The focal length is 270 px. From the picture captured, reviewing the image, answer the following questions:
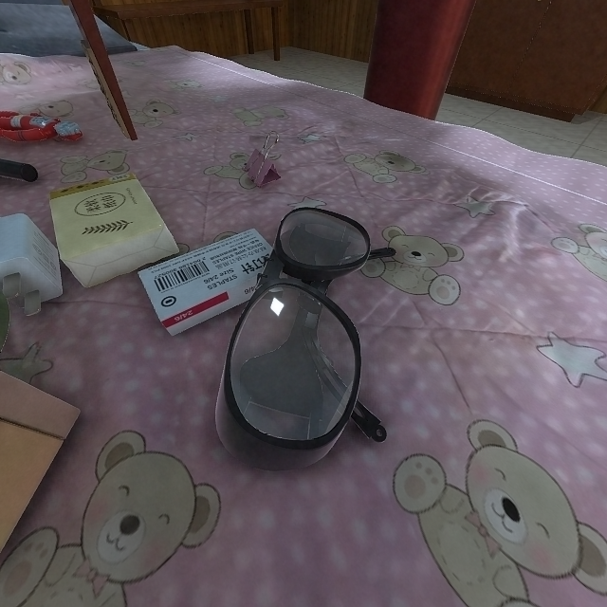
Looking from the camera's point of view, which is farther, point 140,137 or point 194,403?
point 140,137

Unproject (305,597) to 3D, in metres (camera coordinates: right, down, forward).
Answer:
(0.001, 0.086, 0.079)

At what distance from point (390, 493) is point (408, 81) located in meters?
0.510

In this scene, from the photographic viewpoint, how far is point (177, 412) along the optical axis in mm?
114

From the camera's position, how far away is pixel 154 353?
0.427ft

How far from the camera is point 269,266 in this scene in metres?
0.126

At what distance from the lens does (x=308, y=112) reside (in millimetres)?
333

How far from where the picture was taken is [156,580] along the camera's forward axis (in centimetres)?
8.3

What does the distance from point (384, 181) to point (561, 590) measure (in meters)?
0.242

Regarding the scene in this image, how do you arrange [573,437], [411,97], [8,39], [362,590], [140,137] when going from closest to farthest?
[362,590] < [573,437] < [140,137] < [411,97] < [8,39]

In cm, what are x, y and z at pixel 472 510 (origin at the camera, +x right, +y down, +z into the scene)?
(5.9, 7.2, 9.3)

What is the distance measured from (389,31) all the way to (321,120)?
0.648 ft

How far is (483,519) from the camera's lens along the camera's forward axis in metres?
0.092

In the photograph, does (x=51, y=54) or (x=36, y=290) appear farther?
(x=51, y=54)

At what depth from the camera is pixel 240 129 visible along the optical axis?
0.992 ft

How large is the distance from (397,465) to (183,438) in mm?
84

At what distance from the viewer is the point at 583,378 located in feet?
0.404
